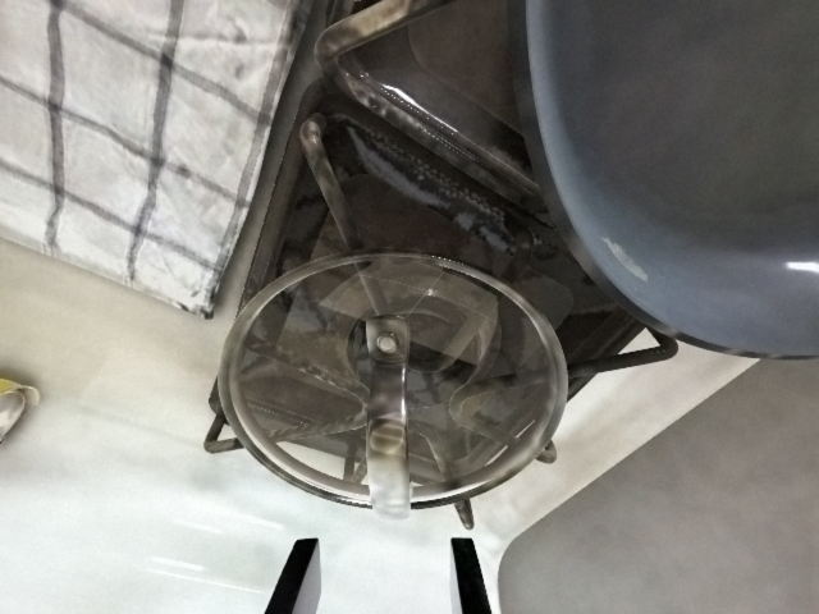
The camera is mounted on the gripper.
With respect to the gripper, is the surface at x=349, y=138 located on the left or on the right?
left
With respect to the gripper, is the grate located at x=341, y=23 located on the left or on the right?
left
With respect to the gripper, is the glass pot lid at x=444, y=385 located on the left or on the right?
right
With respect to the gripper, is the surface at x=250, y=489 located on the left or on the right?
left
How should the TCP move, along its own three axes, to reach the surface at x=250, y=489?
12.0 cm left / 8.2 cm down / 13.0 cm forward
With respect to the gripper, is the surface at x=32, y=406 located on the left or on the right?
left
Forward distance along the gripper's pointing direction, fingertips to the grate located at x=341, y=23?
around 1.6 cm
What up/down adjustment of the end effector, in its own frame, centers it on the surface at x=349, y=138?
15.8 cm up
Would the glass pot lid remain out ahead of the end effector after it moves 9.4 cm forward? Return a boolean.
false
